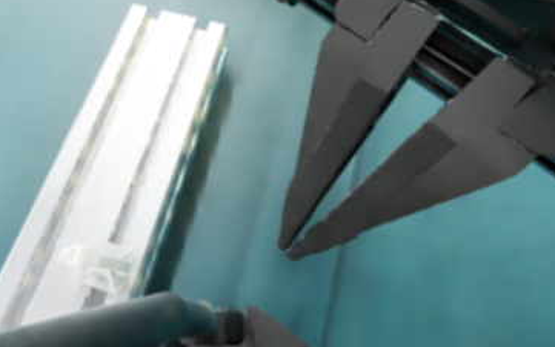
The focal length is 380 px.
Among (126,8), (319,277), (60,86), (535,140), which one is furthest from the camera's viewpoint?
(126,8)

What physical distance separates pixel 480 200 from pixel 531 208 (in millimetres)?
28

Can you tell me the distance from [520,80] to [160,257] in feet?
0.53

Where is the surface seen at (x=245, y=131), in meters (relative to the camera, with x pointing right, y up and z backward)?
(-0.021, 0.025, -0.231)

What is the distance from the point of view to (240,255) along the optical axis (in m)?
0.20

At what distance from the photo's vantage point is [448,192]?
118 millimetres

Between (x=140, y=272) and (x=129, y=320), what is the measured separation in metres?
0.15

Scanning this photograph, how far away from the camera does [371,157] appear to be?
23.8cm

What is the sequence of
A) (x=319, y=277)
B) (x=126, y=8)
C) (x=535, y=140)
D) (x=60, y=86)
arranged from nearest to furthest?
(x=535, y=140)
(x=319, y=277)
(x=60, y=86)
(x=126, y=8)

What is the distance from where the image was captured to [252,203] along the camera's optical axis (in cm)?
21.3

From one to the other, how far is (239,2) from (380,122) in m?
0.13

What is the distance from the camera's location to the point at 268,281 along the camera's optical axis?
0.647ft

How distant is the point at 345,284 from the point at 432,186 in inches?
3.98

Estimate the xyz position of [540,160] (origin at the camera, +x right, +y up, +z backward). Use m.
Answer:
(0.085, 0.004, -0.143)

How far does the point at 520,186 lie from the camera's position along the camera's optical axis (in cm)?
24.5

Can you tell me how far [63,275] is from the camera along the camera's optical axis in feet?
0.50

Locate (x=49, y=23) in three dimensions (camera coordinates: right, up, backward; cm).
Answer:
(-15.4, 10.1, -24.2)

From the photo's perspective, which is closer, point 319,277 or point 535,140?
point 535,140

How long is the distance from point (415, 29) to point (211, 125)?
0.14 m

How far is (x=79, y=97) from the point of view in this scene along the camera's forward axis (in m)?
0.22

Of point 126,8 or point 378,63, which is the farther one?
point 126,8

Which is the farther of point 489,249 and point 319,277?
point 489,249

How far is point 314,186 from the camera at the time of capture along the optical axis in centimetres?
13.7
